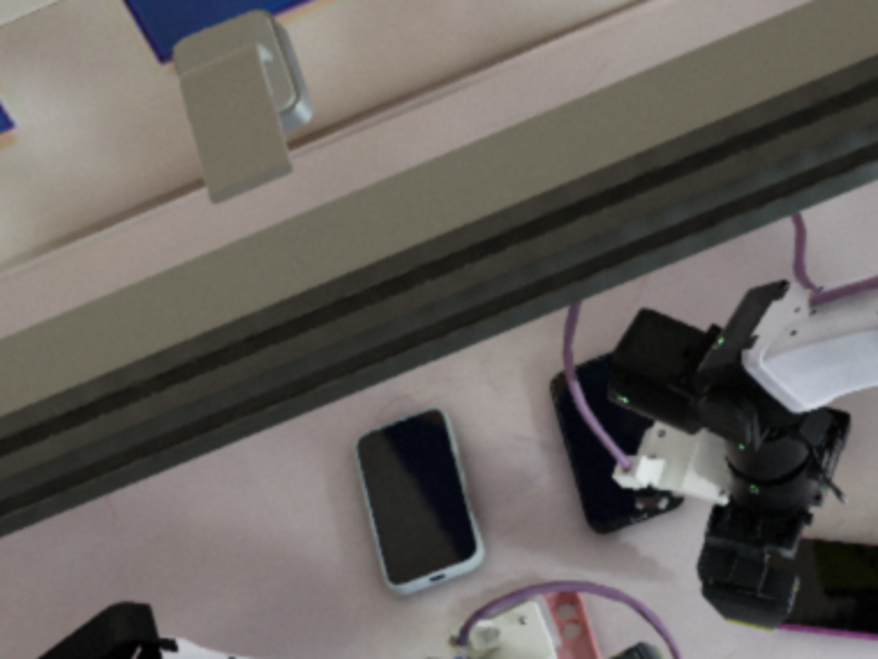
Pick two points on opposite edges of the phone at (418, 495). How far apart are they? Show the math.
True span ≈ 7.0 cm
Edge pixels: (371, 508), (461, 485)
Apparent span = √((461 - 371)² + (508 - 485)²) = 93 px
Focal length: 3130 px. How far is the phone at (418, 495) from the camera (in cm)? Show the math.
Distance from the camera = focal length · true span / apparent span = 3130 · 7.0 / 93 = 235.6 cm
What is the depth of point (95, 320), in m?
1.17
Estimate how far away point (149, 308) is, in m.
1.17
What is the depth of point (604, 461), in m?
2.27
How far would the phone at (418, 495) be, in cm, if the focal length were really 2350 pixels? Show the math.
Distance from the camera = focal length · true span / apparent span = 2350 · 7.0 / 93 = 176.9 cm
